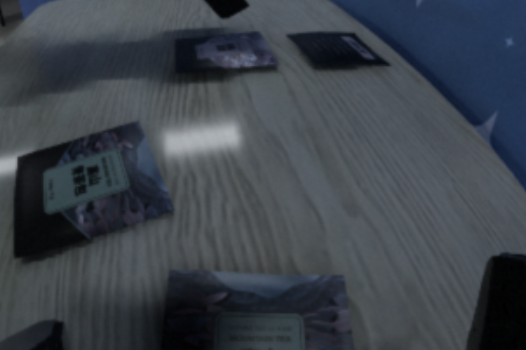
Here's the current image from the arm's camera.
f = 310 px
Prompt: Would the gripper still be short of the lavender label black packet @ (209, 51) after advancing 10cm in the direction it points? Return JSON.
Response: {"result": true}

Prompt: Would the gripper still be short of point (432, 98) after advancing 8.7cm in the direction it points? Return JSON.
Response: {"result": true}

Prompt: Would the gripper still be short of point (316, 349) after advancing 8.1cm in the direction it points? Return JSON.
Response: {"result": false}

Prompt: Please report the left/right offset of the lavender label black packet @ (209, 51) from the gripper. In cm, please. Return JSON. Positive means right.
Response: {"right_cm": -4.6}

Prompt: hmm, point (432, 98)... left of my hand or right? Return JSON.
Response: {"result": "right"}

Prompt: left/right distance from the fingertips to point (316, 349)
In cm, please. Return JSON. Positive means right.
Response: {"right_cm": 1.9}

